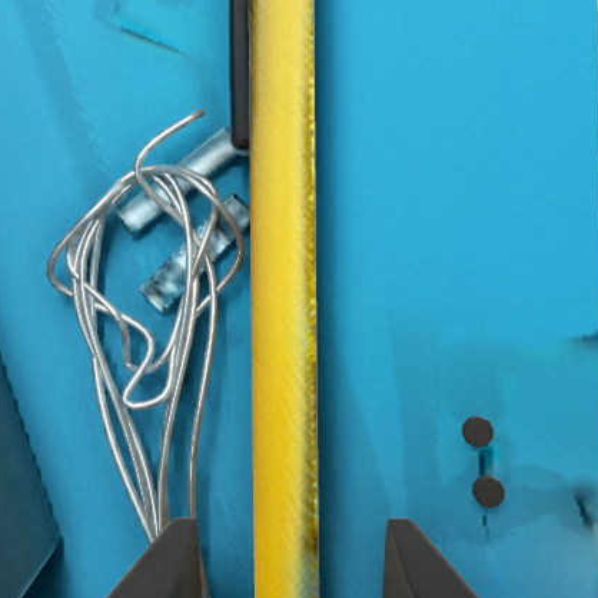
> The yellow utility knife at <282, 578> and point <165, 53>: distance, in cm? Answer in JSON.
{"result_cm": 7.5}
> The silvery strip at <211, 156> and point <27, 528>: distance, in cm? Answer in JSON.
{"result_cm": 5.7}
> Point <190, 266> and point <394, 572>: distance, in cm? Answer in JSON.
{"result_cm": 4.9}
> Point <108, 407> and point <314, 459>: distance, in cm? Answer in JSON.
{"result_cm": 3.5}
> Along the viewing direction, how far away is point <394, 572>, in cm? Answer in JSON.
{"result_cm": 10.4}
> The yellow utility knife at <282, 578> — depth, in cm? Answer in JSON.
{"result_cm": 11.6}
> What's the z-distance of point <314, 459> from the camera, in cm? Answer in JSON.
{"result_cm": 11.6}
